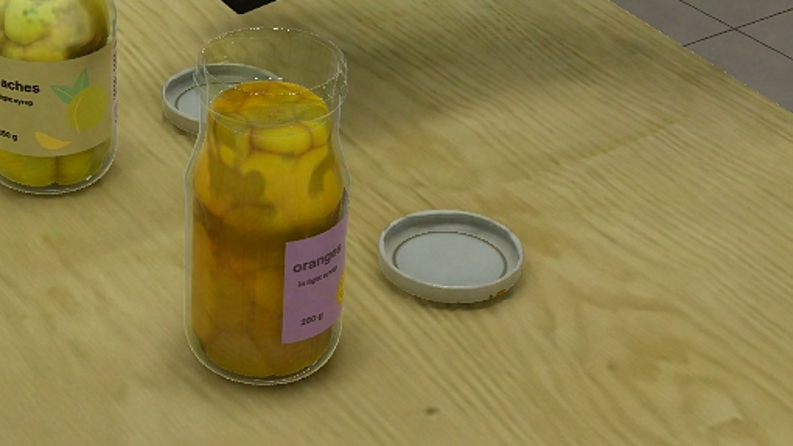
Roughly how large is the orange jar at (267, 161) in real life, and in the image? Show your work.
Actual size ≈ 13.4 cm
Endpoints: (267, 26), (267, 385)
Size in pixels = 385 - 26 = 359 px
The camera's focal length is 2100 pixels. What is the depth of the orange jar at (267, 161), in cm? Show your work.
Distance = focal length × actual size / size in pixels = 2100 × 13.4 / 359 = 78.4 cm
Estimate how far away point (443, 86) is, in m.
0.998
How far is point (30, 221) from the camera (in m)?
0.887
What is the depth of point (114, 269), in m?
0.856
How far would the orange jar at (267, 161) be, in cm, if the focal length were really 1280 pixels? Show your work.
Distance = focal length × actual size / size in pixels = 1280 × 13.4 / 359 = 47.8 cm
